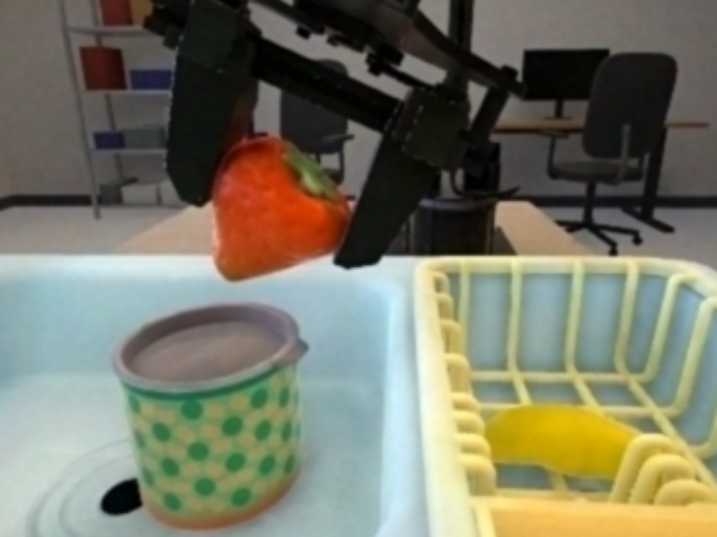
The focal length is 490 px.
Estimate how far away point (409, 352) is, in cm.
16.8
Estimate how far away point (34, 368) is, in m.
0.257
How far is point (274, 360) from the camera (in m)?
0.164
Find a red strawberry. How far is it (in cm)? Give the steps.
Location: (294, 192)
Opposite edges: (254, 138), (291, 267)
Apparent span = sqrt((291 - 254)^2 + (267 - 138)^2) = 134 px
Real span ≈ 3.7 cm
Distance from the camera = focal length * real span / apparent span = 490 * 3.7 / 134 = 13.5 cm
